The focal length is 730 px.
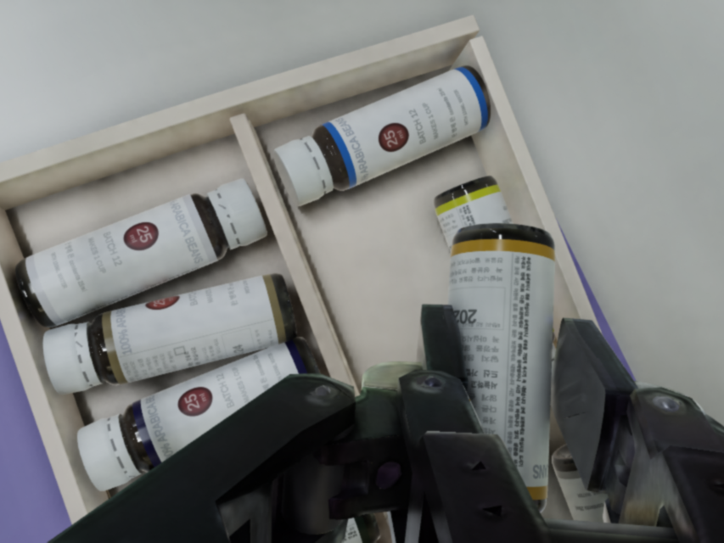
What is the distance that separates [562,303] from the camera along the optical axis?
0.856 ft

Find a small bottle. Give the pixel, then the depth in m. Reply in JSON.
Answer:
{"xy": [378, 139], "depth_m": 0.248}

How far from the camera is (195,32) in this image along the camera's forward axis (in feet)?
0.88

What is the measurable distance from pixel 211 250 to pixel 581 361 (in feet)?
0.44

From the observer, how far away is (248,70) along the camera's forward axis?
10.69 inches

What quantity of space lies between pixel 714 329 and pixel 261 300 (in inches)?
7.15

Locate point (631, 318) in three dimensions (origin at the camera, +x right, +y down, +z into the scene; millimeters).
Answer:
(105, 18, 287)

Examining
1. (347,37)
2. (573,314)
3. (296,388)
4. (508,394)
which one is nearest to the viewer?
(296,388)

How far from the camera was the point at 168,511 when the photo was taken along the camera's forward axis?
0.294 feet

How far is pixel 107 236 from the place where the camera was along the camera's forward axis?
233 mm

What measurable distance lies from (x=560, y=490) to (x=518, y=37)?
17.5 cm

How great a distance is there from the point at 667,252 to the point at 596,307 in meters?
0.04

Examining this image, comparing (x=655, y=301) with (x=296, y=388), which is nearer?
(x=296, y=388)

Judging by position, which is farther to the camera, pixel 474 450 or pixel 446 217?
pixel 446 217

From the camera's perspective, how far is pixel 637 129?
29.5cm

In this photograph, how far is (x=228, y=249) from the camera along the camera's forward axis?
0.26 meters

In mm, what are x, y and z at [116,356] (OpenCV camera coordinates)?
(-76, 27, 228)

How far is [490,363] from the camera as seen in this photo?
0.518ft
